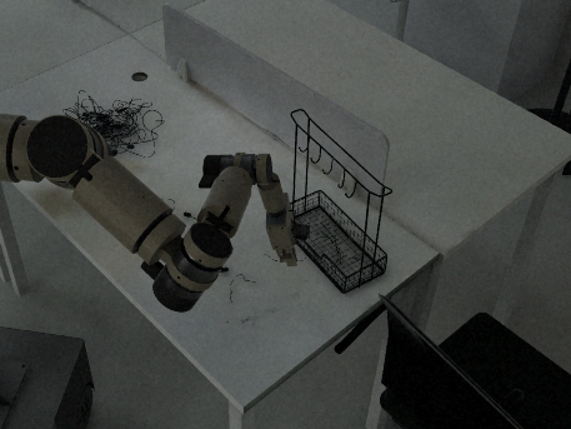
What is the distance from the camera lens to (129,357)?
2.549m

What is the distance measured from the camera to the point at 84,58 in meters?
2.390

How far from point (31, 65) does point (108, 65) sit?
22.1cm

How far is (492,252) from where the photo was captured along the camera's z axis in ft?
9.611

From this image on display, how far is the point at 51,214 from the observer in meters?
1.932

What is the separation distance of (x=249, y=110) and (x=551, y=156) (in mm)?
787

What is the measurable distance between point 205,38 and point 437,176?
0.702 metres

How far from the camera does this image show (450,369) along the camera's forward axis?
68.11 inches

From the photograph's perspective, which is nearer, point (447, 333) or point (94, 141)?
point (94, 141)

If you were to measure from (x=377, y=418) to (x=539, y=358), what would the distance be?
0.483 meters

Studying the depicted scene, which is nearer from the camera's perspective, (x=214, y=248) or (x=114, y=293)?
(x=214, y=248)

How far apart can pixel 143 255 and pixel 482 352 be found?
3.694ft

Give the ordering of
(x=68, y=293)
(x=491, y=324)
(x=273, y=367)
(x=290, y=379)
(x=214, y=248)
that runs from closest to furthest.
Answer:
(x=214, y=248) < (x=273, y=367) < (x=491, y=324) < (x=290, y=379) < (x=68, y=293)

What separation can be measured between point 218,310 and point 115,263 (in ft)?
0.879

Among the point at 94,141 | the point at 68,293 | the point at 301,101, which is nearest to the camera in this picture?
the point at 94,141

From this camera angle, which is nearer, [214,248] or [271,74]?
[214,248]

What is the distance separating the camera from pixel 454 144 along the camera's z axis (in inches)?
85.47

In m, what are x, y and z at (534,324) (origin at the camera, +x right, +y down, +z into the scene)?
(0.800, 0.354, 2.710)

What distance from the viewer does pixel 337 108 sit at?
6.285ft

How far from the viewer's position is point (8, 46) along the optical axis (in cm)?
241.8

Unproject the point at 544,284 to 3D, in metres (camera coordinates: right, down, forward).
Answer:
(0.870, 0.235, 2.833)

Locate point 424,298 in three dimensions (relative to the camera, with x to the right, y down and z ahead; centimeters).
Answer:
(34.1, 20.6, 206.0)

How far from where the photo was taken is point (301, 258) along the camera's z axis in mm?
1867
